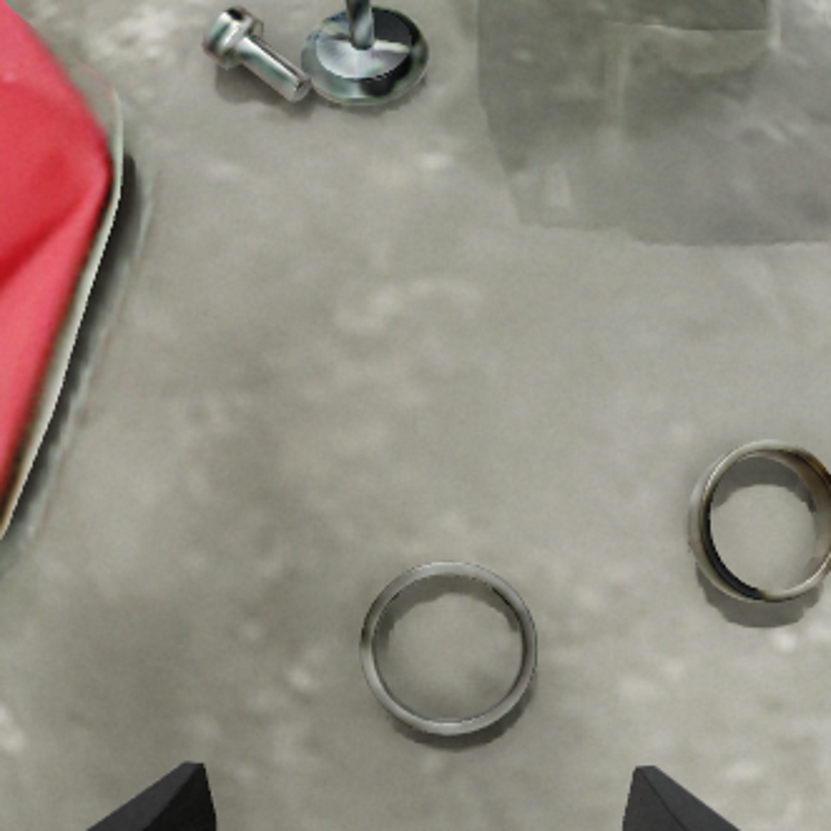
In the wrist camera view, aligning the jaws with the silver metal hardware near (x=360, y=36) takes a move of 0.016 m left and 0.121 m up.
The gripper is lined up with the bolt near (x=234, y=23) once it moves 0.047 m left and 0.126 m up.
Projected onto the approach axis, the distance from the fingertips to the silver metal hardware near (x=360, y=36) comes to 0.112 m.
